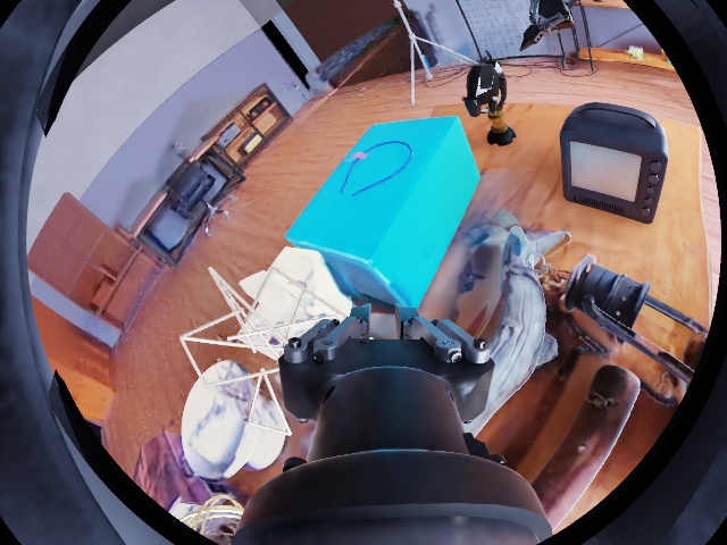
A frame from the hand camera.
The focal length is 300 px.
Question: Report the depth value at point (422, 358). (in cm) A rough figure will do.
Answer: 12 centimeters

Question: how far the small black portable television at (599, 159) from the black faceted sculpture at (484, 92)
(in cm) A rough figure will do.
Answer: 28 centimeters

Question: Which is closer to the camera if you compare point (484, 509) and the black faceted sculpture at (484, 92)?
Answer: point (484, 509)

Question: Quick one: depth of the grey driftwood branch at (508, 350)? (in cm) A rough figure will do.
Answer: 30 centimeters

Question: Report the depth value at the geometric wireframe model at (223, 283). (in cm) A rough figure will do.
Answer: 32 centimeters

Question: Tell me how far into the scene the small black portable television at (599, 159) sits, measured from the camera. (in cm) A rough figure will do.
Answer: 34 centimeters

